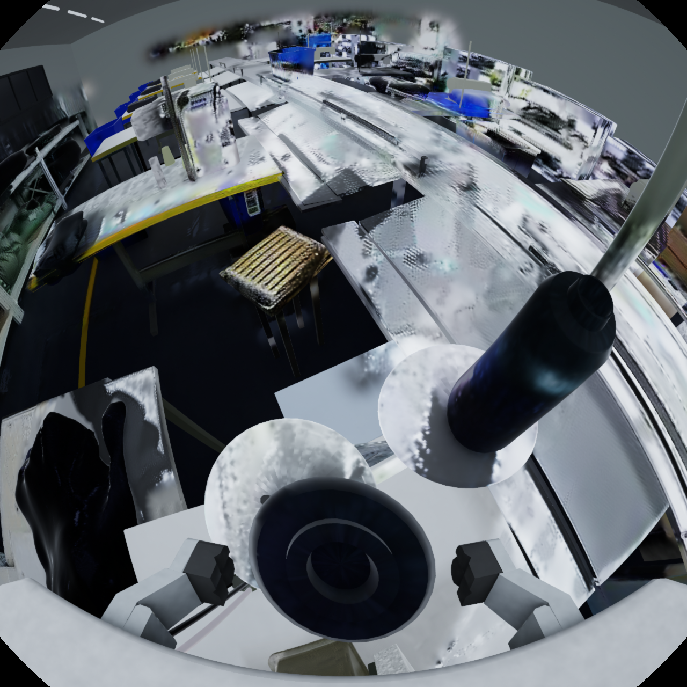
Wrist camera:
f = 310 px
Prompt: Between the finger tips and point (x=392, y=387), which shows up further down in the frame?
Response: The finger tips.

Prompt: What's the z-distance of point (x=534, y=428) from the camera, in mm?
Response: 209

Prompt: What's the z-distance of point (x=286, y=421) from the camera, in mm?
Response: 217

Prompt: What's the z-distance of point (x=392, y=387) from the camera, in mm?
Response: 232

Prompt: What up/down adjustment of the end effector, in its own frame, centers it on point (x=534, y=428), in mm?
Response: down 18

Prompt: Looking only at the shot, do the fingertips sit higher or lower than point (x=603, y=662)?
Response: Higher.

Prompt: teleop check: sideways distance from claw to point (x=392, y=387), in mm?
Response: right 37

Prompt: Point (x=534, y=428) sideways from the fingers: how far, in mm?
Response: right 152

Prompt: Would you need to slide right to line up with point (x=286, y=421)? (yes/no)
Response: No.

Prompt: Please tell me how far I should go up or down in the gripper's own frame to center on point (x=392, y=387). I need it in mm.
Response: up 11

